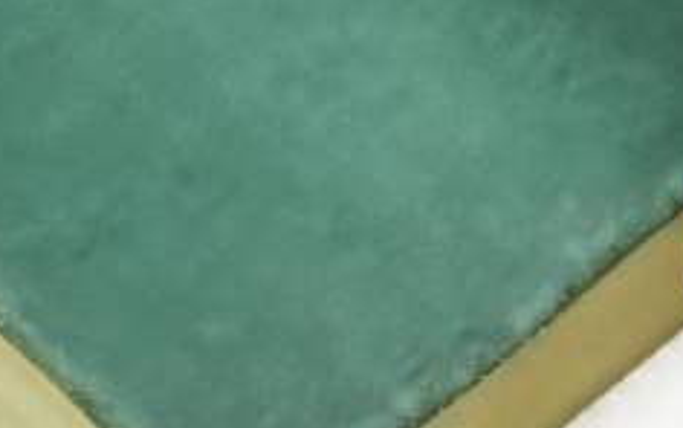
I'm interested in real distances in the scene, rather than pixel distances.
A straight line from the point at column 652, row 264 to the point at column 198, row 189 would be 5 centimeters long.
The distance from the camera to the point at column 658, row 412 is 54 centimeters.
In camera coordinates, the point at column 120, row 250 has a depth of 51 centimeters.
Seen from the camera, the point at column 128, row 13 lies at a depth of 52 centimeters.
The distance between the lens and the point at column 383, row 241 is 51 centimeters.
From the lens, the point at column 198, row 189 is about 51 centimeters away.
